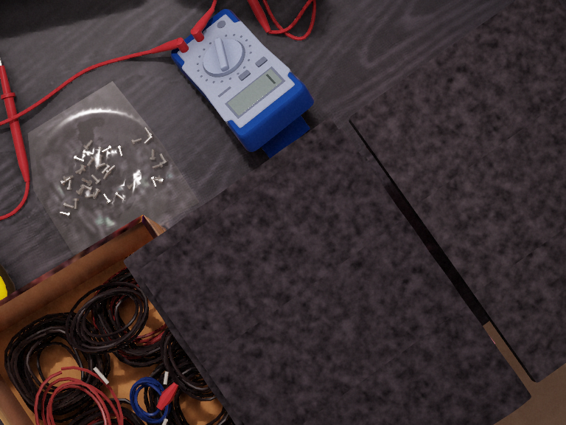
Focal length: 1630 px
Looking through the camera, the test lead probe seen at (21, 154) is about 1.41 m away.
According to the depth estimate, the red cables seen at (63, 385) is 1.33 m from the camera.
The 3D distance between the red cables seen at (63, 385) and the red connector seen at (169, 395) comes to 0.09 m.
